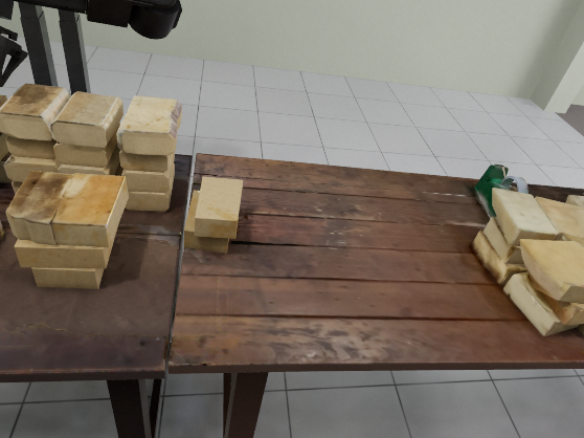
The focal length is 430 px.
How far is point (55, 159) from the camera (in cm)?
86.0
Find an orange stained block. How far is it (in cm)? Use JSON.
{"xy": [75, 215], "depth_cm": 68.6}
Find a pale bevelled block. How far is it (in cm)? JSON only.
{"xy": [144, 133], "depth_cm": 82.0}
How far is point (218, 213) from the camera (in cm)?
82.5
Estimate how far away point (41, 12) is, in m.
1.231
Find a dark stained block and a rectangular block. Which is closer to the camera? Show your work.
Dark stained block: at (44, 189), depth: about 71.9 cm
Rectangular block: at (219, 211), depth: about 83.0 cm
Comparison: 71.9 < 83.0
Closer to the camera: dark stained block
